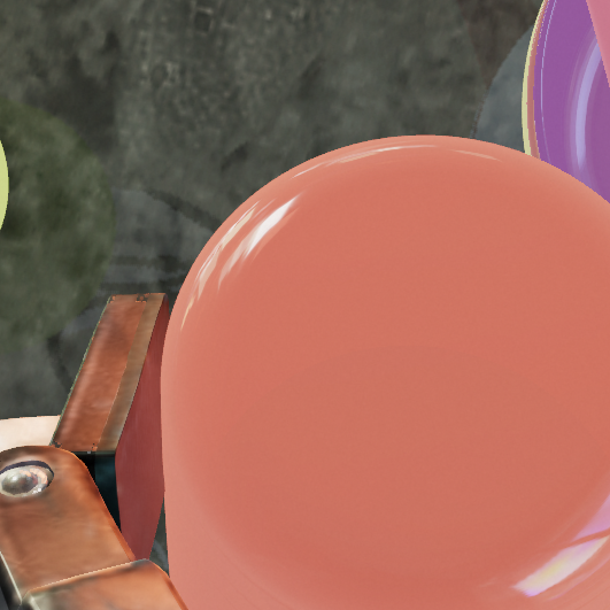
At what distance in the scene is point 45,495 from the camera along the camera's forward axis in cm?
12.0

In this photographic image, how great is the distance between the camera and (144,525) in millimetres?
147

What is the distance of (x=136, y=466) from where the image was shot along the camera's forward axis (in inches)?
5.57

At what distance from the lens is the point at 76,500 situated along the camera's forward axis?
0.390ft

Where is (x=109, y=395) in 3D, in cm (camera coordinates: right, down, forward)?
(-2.0, 0.9, 14.0)

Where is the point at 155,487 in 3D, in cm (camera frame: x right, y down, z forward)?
(-1.7, 2.1, 15.5)

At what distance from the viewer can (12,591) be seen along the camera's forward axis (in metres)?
0.11

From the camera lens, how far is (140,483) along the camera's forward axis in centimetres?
14.4

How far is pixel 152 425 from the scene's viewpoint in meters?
0.15

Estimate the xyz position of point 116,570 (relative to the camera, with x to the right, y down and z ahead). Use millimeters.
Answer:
(-15, 21, 104)

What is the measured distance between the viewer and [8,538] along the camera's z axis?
0.11m

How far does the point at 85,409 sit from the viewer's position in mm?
138
